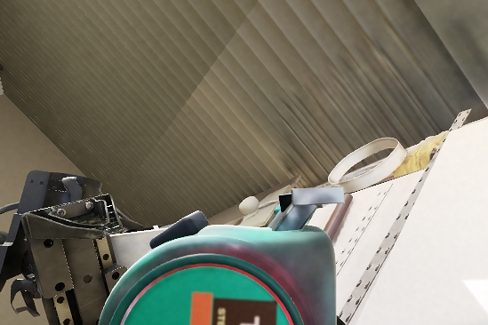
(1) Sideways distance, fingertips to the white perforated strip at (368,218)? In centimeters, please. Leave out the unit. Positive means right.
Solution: 21.7
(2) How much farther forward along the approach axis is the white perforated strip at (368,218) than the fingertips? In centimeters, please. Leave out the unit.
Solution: 32.2
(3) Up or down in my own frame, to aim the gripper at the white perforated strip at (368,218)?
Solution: down
